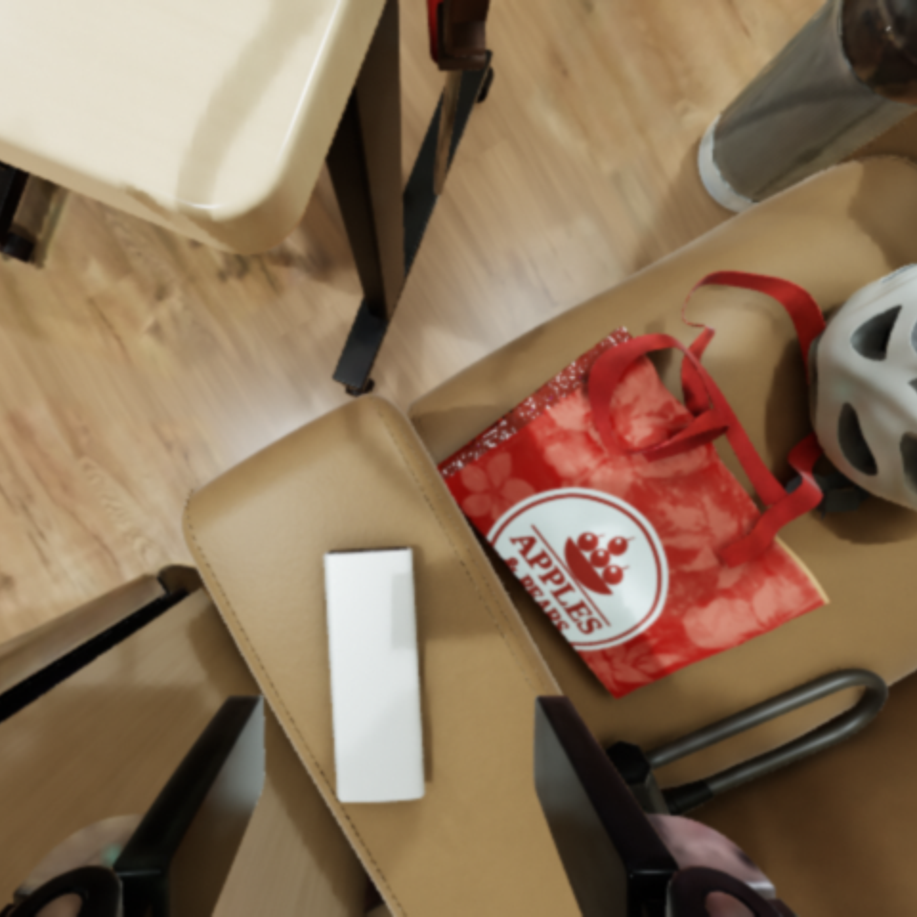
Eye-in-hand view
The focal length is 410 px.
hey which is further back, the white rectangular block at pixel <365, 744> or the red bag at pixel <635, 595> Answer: It would be the red bag.
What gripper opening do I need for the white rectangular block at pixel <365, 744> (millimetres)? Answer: 32 mm
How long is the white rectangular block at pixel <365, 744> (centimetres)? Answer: My estimate is 9.3 cm.
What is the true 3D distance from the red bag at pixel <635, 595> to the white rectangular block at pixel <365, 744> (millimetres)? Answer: They're about 305 mm apart.
